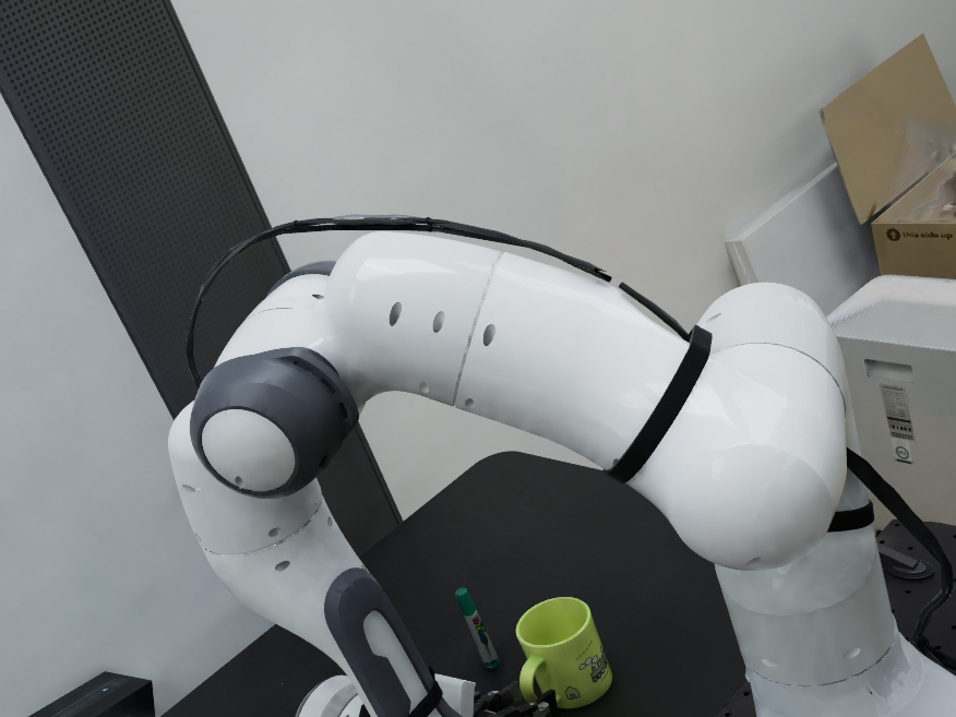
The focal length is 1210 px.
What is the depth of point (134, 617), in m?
2.093
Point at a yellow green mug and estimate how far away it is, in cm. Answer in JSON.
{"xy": [566, 628], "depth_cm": 140.9}
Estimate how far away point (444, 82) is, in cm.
220.5
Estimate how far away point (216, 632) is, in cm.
219.1
